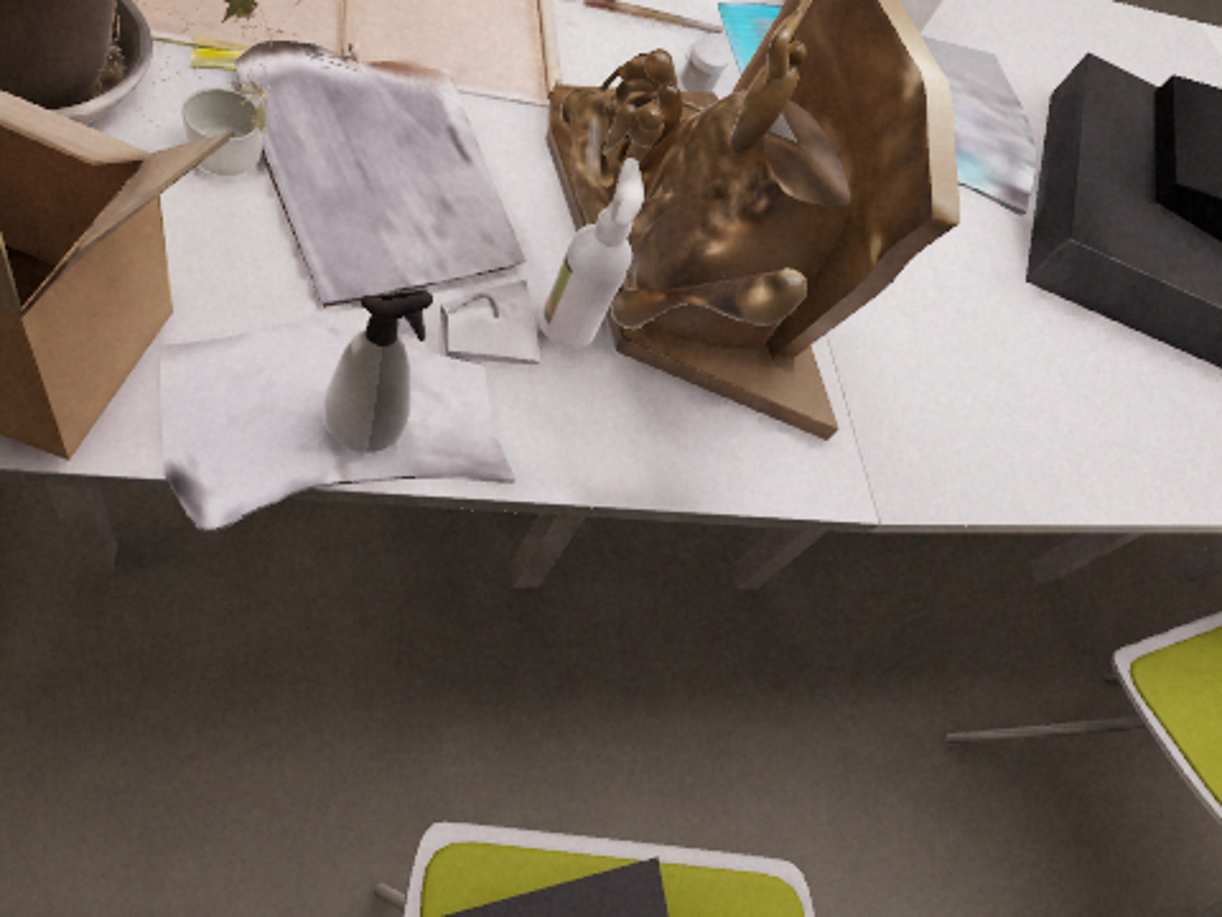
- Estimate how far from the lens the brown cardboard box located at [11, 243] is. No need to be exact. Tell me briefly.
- Roughly 0.92 m.
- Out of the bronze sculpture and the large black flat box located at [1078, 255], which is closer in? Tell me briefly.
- The bronze sculpture.
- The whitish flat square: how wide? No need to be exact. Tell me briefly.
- Somewhere near 0.08 m.
